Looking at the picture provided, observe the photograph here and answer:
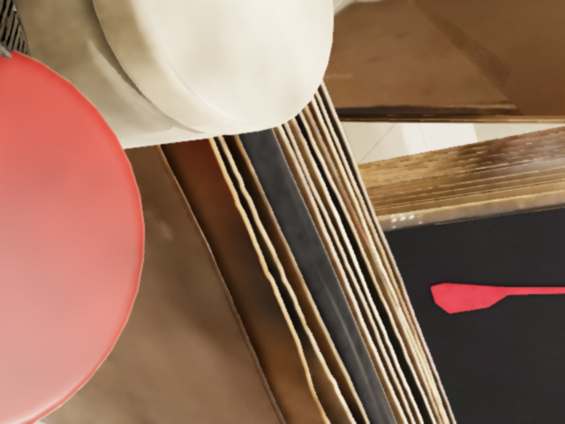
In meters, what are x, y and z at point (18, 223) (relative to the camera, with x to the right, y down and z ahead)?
(-0.064, 0.003, 0.161)

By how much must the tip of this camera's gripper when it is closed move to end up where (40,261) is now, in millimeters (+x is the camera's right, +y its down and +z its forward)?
(12, 4, -32)

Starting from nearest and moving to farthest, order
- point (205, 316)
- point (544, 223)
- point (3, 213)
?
point (3, 213) → point (205, 316) → point (544, 223)

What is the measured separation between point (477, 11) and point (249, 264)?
1.357 meters

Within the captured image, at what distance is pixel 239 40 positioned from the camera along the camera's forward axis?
223mm

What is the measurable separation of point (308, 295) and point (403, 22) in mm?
1357

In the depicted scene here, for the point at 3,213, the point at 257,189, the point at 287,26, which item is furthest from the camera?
the point at 257,189

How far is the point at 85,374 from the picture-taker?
0.174 meters

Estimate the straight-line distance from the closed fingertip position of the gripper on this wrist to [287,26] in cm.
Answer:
11.5

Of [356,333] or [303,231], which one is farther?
[356,333]

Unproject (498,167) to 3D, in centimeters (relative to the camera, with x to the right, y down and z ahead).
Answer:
(42.6, -8.8, 131.1)

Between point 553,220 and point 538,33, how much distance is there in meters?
0.489

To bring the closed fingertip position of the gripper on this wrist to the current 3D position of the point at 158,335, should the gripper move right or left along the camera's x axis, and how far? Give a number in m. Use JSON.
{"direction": "left", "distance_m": 0.037}

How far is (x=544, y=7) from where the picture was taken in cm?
151.3

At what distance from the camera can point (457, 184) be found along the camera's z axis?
1.299 metres

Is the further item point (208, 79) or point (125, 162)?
point (208, 79)

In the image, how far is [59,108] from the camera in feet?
0.557

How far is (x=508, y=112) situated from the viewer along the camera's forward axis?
1231 mm

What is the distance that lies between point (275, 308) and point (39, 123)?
1.058ft

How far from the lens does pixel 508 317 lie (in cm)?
129.8

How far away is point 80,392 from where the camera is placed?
2.611ft

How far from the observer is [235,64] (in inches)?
8.69

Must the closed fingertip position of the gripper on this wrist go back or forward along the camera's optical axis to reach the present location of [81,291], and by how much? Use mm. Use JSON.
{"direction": "back", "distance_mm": 24}

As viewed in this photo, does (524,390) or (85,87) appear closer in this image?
(85,87)

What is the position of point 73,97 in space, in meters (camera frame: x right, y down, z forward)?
(-0.054, -0.030, 0.173)

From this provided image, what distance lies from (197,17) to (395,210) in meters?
1.131

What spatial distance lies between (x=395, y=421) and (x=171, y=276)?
0.231 metres
